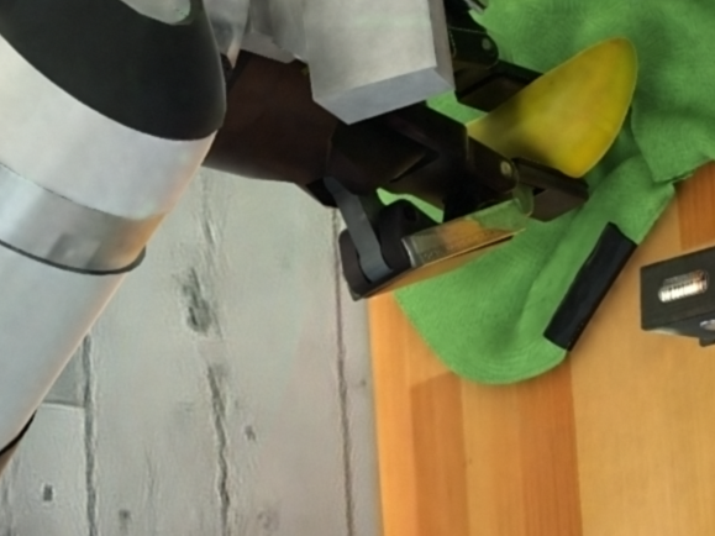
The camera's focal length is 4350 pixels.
the spot at pixel column 87, row 84 z-depth - 4 ft
sensor-to-spot at pixel column 656, row 531 distance - 5 ft
camera-to-spot at pixel column 714, row 234 distance - 5 ft
